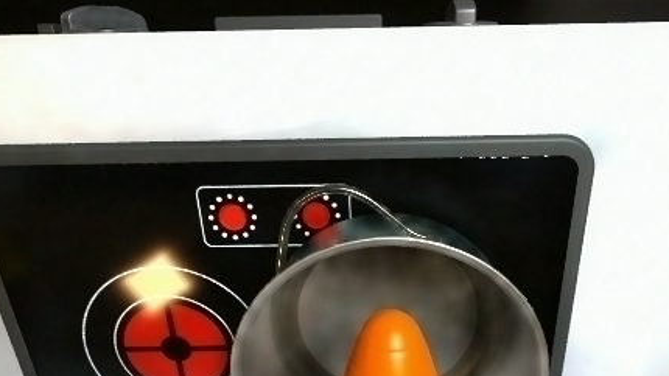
The actual distance between the spot at pixel x=14, y=142 and the spot at pixel x=161, y=118 is close to six centimetres.
The distance from the camera to the spot at pixel x=391, y=313 comes out to thirteen centimetres.
From the spot at pixel x=7, y=291 to the spot at pixel x=204, y=271 it is ten centimetres.
The spot at pixel x=7, y=291 is at a depth of twenty-four centimetres.
Relative to the camera, the spot at pixel x=14, y=142 sits at a depth of twenty-two centimetres.
Looking through the camera, the spot at pixel x=204, y=271 is about twenty-three centimetres away.
From the viewpoint of this photo, the spot at pixel x=161, y=118 is twenty-one centimetres away.
